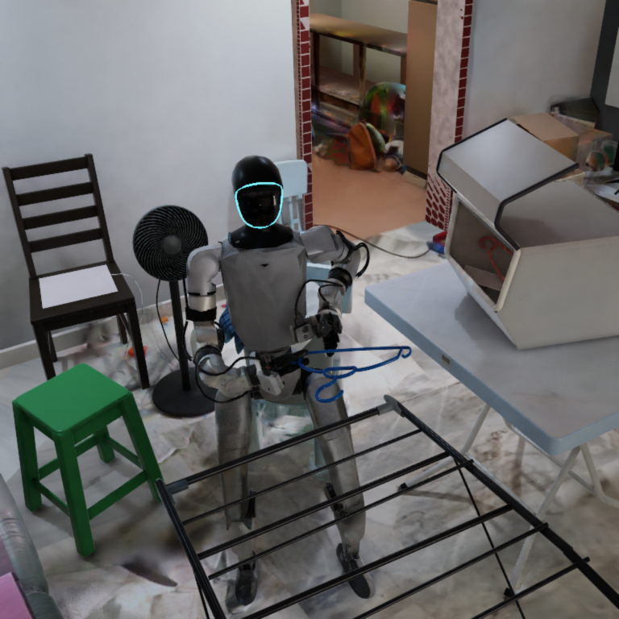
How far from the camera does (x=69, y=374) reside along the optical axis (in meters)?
2.328

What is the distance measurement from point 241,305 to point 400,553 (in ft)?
2.566

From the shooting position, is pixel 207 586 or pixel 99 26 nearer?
pixel 207 586

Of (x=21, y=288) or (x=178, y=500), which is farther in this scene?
(x=21, y=288)

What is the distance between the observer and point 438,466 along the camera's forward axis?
96.19 inches

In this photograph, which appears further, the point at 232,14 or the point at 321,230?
the point at 232,14

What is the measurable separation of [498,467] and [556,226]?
1.080 m

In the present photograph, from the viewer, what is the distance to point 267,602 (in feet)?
6.946

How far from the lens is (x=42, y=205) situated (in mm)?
2959

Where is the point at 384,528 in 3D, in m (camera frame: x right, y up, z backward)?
(0.238, -0.698, -2.342)

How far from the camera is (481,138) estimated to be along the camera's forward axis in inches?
74.33

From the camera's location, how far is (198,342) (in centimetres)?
170.5

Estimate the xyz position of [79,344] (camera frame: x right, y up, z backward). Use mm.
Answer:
(-1034, -157, -3296)

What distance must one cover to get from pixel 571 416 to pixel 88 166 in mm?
2049

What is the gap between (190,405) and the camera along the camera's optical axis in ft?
9.436

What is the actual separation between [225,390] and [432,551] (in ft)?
3.322

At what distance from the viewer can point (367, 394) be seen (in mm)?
2934
